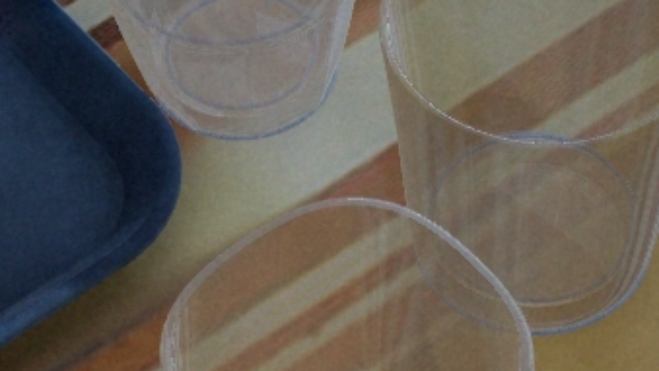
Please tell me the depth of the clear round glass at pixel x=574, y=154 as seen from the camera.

Around 43.9 centimetres

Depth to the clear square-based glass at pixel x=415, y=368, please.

Around 47.2 centimetres

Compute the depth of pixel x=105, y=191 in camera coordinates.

Around 53.3 centimetres

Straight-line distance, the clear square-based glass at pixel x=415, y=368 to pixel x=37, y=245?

Around 10.7 centimetres

